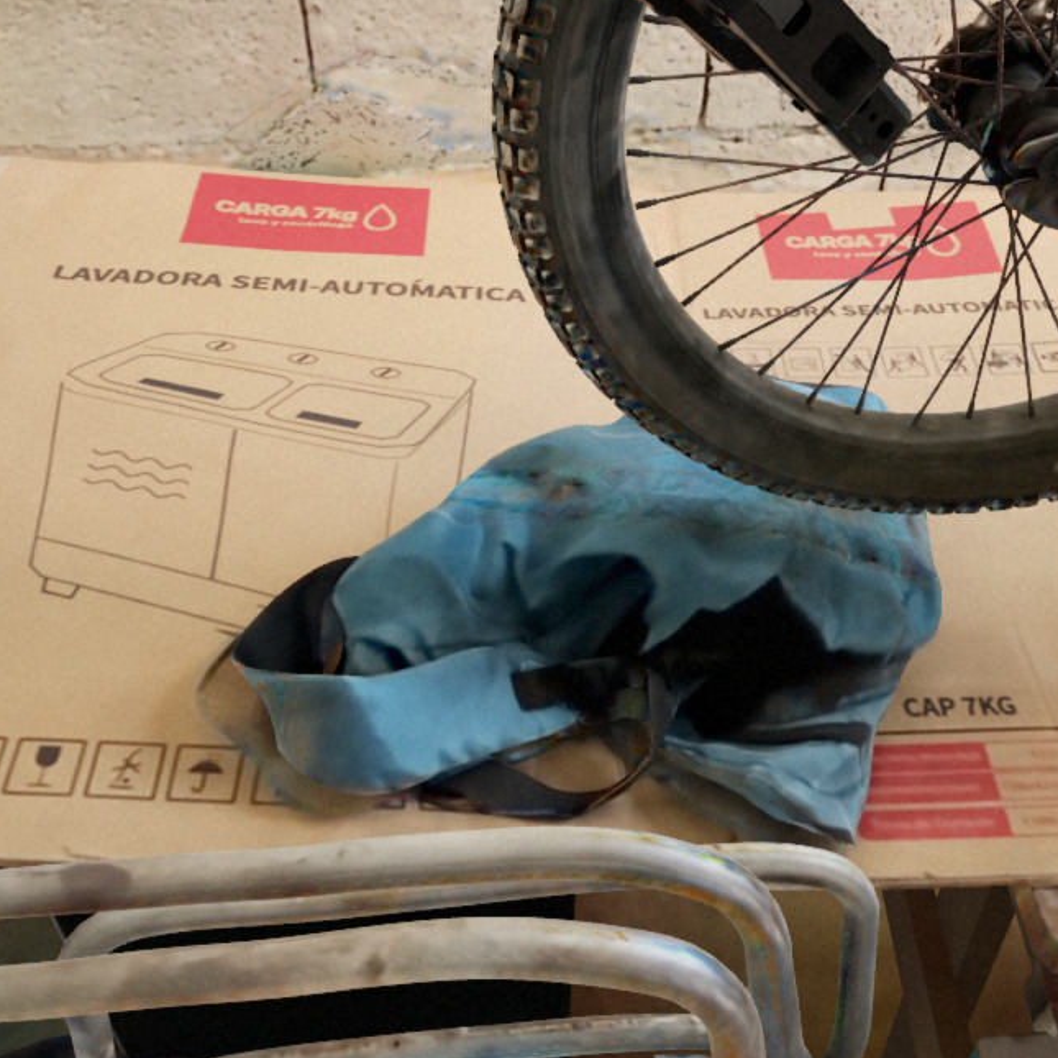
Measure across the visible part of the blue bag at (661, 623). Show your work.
Real size ≈ 43.0 cm
Edge pixels: (282, 592), (925, 646)
Apparent size = √((925 − 282)² + (646 − 592)²) = 645 px
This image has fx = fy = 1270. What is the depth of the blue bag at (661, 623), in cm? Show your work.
Depth = focal length × real size / apparent size = 1270 × 43.0 / 645 = 84.7 cm
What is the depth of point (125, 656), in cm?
88.0
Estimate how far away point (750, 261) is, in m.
1.29
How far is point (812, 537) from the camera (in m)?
0.82
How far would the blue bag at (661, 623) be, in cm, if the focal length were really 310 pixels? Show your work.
Depth = focal length × real size / apparent size = 310 × 43.0 / 645 = 20.7 cm
